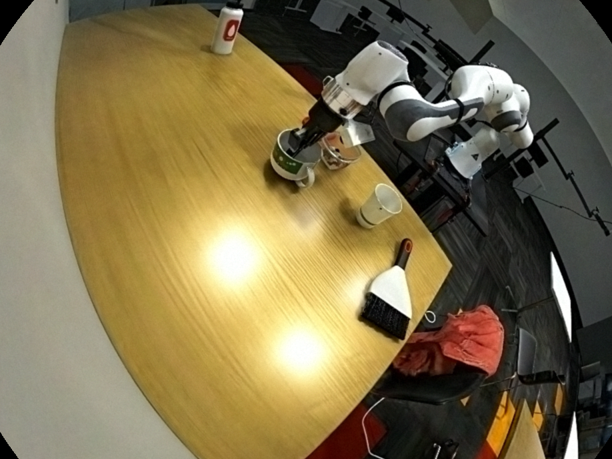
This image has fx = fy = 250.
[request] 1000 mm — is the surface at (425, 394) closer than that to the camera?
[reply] yep
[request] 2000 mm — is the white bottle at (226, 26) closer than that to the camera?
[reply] yep
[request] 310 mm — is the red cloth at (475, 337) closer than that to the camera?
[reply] nope
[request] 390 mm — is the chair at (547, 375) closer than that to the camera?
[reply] nope
